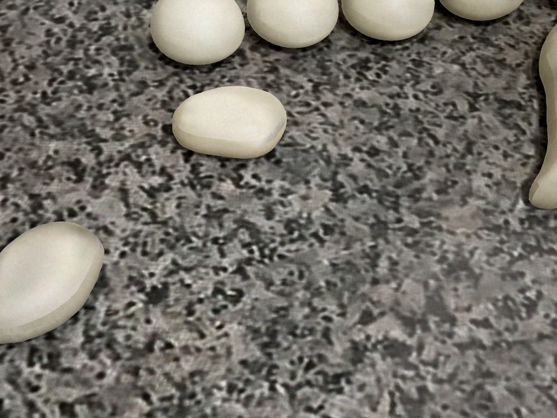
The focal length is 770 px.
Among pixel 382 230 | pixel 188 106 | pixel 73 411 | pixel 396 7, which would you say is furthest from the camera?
pixel 396 7

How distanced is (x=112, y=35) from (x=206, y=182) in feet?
0.433

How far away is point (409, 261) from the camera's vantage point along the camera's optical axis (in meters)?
0.355

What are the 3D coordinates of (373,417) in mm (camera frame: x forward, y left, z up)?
(307, -38, -83)

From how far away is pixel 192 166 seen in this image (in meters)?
0.393

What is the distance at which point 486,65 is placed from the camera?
44.2 cm

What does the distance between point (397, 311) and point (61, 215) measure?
0.165 m

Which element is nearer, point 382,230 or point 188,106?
point 382,230

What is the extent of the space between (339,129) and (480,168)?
0.076m

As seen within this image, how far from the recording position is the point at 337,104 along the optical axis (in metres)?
0.422

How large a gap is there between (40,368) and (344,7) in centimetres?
26.3

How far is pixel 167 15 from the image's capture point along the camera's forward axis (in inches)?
16.61

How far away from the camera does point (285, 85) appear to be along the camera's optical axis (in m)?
0.432

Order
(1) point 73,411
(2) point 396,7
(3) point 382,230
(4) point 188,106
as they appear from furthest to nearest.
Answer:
(2) point 396,7, (4) point 188,106, (3) point 382,230, (1) point 73,411

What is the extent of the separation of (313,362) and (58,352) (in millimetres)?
107

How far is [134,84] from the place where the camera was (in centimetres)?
43.3

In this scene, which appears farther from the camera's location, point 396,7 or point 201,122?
point 396,7

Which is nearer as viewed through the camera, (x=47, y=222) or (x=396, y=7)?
(x=47, y=222)

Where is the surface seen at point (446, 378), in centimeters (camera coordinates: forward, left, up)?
(31.7, -6.9, -7.0)

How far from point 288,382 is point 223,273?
6.1 cm

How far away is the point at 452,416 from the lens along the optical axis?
30.7 centimetres

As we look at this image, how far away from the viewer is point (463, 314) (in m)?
0.337

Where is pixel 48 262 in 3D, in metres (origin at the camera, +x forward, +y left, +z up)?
(0.330, 0.098, -0.023)
